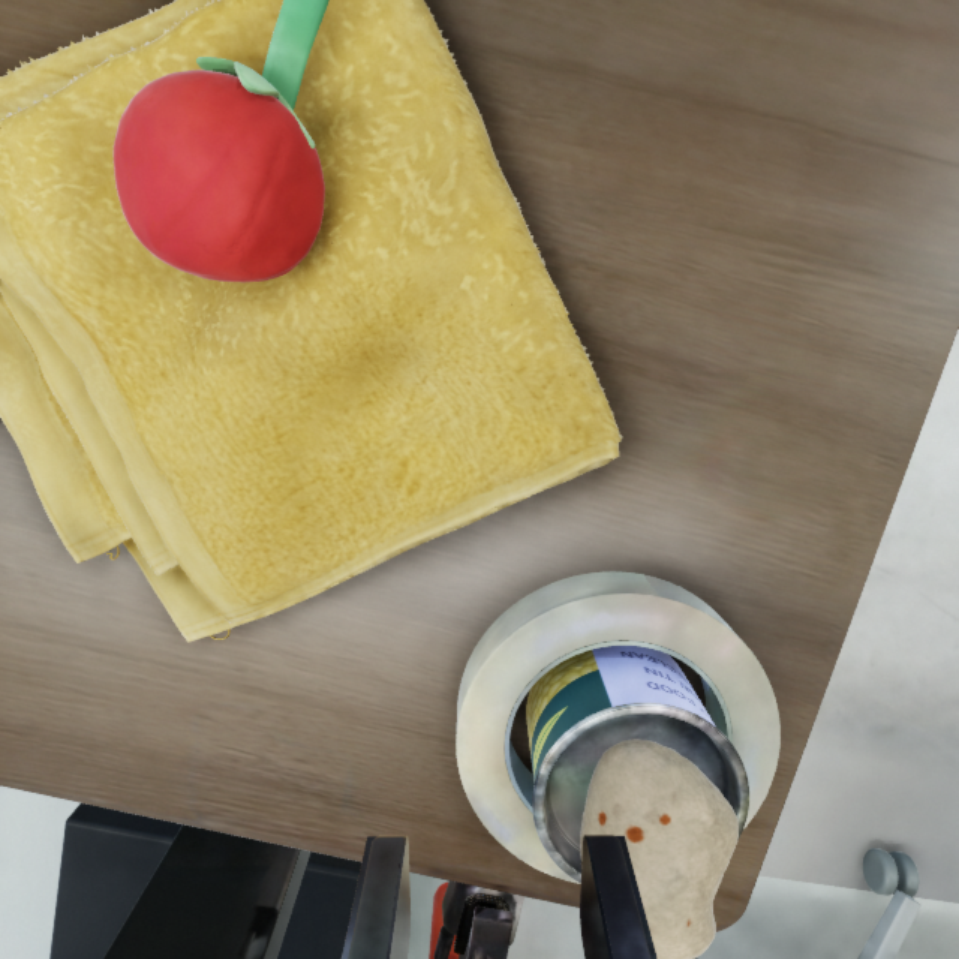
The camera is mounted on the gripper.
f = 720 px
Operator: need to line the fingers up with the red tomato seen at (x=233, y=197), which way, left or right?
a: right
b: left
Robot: b: left
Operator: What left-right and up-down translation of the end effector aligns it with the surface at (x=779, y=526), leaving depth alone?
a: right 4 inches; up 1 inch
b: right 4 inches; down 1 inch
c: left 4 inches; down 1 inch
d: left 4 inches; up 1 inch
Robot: a: right 4 inches; up 1 inch
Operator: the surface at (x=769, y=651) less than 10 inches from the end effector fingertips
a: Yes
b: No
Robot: a: Yes
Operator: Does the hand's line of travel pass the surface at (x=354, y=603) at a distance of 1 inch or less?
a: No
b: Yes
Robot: a: No
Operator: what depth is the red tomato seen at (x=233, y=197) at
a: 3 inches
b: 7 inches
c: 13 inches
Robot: b: 7 inches
